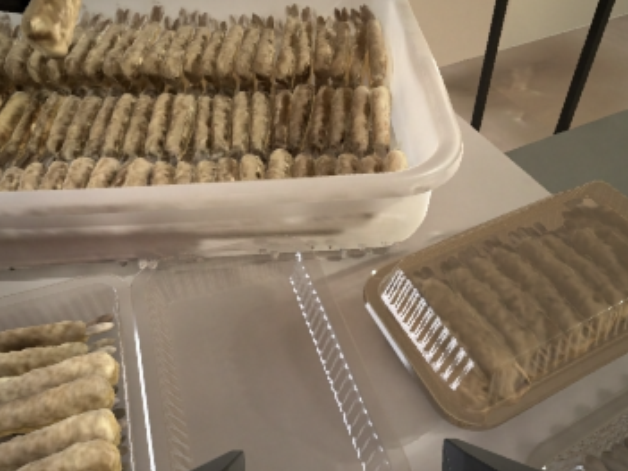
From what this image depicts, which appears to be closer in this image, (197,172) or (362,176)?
(362,176)

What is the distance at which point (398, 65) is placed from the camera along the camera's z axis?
1.564 ft

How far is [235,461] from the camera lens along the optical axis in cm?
9.8

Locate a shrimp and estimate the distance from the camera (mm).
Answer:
[83,394], 269 mm

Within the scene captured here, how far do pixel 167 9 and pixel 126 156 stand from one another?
7.18 inches

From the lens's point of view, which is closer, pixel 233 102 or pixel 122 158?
pixel 122 158

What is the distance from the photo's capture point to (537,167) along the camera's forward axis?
981mm

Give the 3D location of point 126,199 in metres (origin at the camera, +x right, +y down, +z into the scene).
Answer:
(-0.108, -0.021, 0.315)

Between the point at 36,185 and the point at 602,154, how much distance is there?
95.9 cm

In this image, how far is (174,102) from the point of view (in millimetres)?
472

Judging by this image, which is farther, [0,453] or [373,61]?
[373,61]

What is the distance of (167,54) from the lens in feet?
1.62

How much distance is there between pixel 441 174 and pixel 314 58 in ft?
0.74

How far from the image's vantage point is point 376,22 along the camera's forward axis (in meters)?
0.52

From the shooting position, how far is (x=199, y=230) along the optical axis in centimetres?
35.2

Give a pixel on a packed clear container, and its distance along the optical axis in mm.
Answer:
[467, 339], 258 mm

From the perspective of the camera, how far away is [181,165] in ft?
1.36

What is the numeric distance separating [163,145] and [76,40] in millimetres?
159

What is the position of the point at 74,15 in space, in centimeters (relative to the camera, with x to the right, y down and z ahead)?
(-13.2, -12.1, 30.4)
